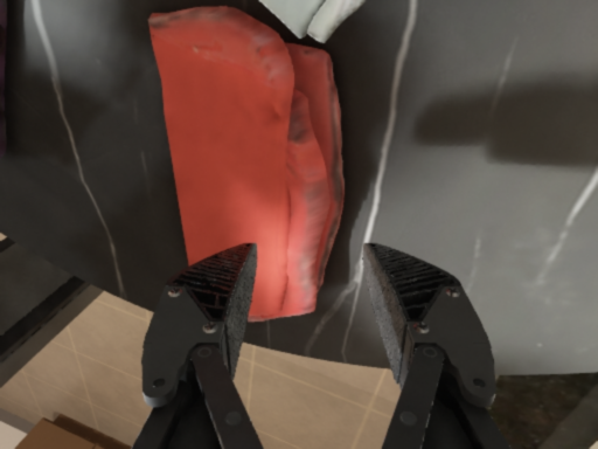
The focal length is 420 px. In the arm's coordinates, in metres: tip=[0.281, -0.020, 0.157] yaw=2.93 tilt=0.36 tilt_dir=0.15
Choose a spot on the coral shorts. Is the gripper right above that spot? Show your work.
Coral shorts: at (227, 142)
Where the gripper would land: (358, 160)
Offset right in the image ~ -0.080 m
Offset up in the image ~ 0.015 m
Image right, in the arm's axes = (cos(yaw), sin(yaw)) = (cos(2.93), sin(2.93)) = (-0.978, 0.210)
Image up, in the arm's axes = (-sin(yaw), cos(yaw)) = (-0.210, -0.978)
Move = offset right * image right + offset up * image up = -0.080 * (-0.978, 0.210) + 0.015 * (-0.210, -0.978) = (0.075, -0.031) m
Target = tip + move = (0.281, -0.020) + (0.075, -0.031) = (0.356, -0.051) m
Distance to move = sqrt(0.075**2 + (-0.031)**2) = 0.081 m
Lined up (within 0.02 m)? 0.081 >= 0.02, so no
